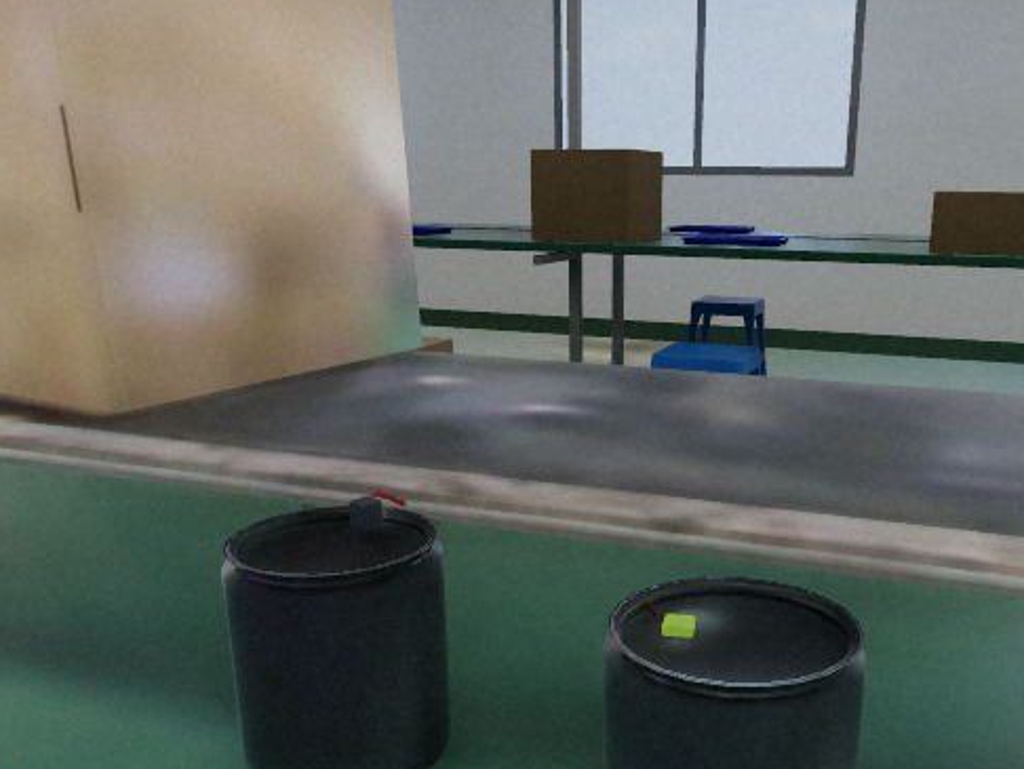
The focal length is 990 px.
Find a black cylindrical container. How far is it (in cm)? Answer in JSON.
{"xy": [296, 624], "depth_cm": 28.3}
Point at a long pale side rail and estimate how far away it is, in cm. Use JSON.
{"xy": [279, 472], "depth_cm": 62.4}
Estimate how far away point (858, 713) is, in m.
0.243
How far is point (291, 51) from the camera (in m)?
0.904
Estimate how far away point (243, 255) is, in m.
0.880
